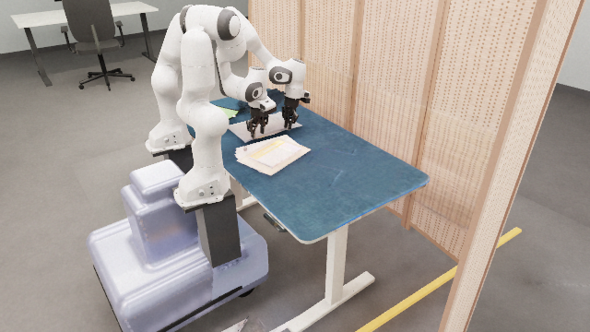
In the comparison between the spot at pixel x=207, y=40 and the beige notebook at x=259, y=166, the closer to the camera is the spot at pixel x=207, y=40.
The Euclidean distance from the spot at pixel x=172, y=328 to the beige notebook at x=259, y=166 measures 2.7 ft.
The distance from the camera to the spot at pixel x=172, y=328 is 5.7 ft.
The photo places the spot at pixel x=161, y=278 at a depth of 5.6 ft.
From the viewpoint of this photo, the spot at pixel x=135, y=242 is 6.1 ft away.
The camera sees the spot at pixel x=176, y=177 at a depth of 5.5 ft.
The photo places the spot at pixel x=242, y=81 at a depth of 5.5 ft.
